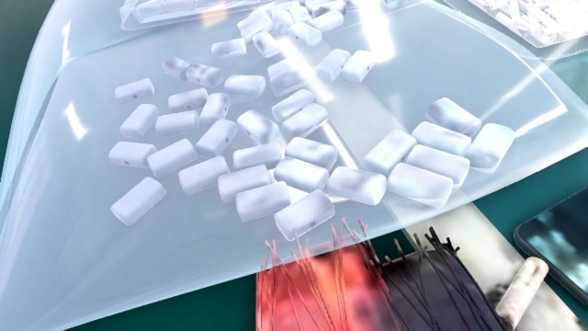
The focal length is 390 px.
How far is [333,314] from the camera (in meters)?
0.162

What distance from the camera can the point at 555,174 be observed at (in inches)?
8.65

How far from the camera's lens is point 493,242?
0.647 ft

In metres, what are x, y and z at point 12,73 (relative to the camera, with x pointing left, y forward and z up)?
(0.328, 0.453, 0.108)

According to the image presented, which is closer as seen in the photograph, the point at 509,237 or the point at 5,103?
the point at 509,237

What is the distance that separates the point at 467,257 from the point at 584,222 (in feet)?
0.190

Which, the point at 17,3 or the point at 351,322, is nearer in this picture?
the point at 351,322

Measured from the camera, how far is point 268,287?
18.0cm

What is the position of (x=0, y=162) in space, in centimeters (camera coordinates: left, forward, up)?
(25.0, 33.1, 0.3)

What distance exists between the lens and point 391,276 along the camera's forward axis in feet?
0.570

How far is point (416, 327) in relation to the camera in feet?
0.512

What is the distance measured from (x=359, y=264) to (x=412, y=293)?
2.6cm

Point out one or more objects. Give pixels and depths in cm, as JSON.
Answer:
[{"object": "pale cylinder", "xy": [532, 277], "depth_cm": 17.3}]

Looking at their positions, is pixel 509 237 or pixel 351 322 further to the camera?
pixel 509 237

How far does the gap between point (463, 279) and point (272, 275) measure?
0.085 metres

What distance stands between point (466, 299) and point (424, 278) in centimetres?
1.8

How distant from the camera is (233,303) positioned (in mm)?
204

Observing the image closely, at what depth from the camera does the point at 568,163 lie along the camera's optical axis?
224mm
